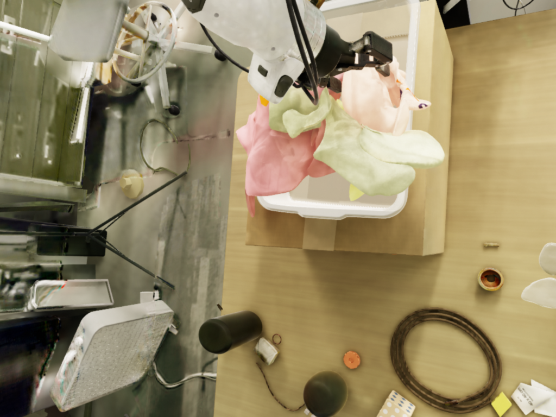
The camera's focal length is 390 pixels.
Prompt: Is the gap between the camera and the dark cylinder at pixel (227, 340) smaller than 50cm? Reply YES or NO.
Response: NO

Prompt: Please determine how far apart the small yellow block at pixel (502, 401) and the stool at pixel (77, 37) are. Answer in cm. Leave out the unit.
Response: 220.4

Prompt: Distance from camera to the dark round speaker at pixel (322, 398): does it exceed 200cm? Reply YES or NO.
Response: NO

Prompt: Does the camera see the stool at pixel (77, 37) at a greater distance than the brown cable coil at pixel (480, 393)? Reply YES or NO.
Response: YES

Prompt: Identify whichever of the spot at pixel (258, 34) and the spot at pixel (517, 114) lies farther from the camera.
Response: spot at pixel (517, 114)

